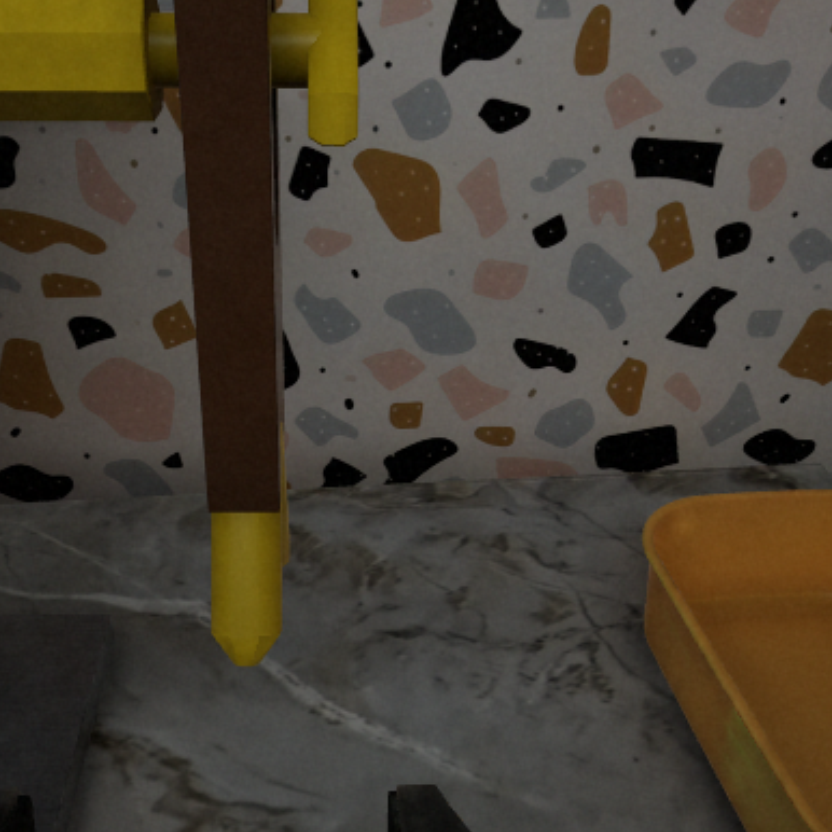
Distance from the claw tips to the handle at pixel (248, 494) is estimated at 3 inches.
